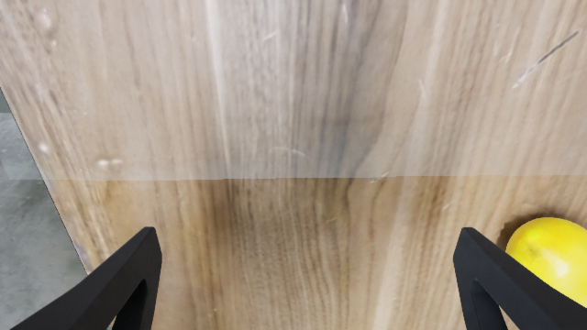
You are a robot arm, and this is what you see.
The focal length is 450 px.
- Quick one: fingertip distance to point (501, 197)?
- 0.203m.
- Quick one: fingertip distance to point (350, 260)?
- 0.200m.
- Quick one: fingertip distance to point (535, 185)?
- 0.211m.
